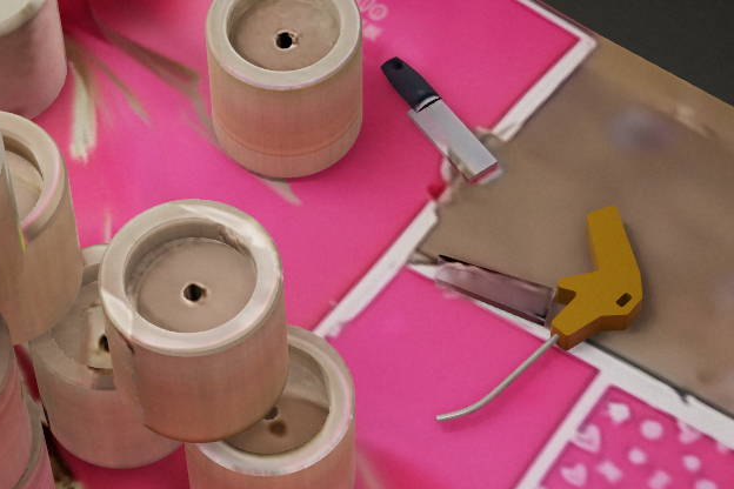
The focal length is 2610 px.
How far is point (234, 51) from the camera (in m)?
2.03
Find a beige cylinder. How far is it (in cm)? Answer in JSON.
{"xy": [314, 99], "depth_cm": 203.2}
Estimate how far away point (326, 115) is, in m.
2.06
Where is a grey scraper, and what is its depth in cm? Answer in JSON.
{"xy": [454, 132], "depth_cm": 213.6}
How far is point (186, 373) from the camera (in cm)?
175.7
